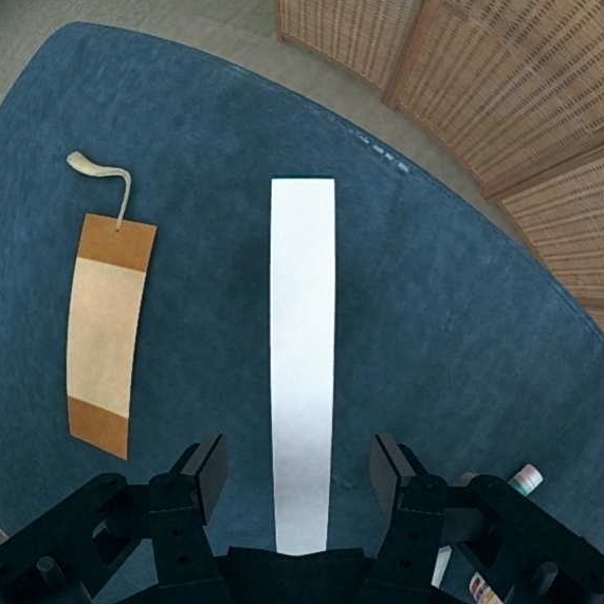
Prompt: Tell me the distance between the camera and the flat tan strip @ (107, 314). Measure in meters. Roughly is fine. Answer in JSON.
Response: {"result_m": 0.22}

Prompt: distance camera the spot at (7, 170)
Measure in meters. Roughly is fine. Answer in JSON.
Response: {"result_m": 0.22}

Prompt: Could you estimate how far the spot at (126, 73) is from the camera? Measure in meters. Roughly is fine. Answer in JSON.
Response: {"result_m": 0.22}

Prompt: The spot at (293, 380) nearer to the lens than the spot at (484, 407)? Answer in JSON.
Response: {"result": true}

Prompt: How far are the flat tan strip @ (107, 314) and the spot at (293, 380) from each other? Measure in meters. Roughly is fine. Answer in JSON.
Response: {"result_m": 0.19}

